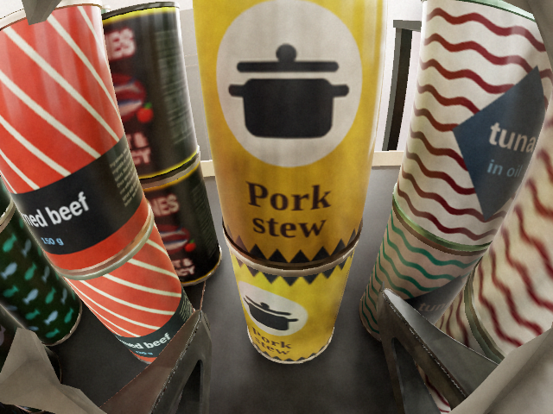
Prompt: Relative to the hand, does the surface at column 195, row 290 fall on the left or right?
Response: left

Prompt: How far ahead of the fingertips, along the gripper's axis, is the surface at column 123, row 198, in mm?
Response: roughly 10 millimetres

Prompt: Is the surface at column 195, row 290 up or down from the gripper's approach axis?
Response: down

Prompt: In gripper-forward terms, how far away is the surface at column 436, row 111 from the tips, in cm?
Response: roughly 1.0 centimetres

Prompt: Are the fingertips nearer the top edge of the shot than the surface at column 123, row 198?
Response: no

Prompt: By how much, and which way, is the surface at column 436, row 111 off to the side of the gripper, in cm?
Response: right by 4.4 centimetres

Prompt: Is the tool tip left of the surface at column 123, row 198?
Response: no

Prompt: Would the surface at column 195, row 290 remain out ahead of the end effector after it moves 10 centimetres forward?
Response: no

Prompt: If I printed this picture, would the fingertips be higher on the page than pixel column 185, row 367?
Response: yes

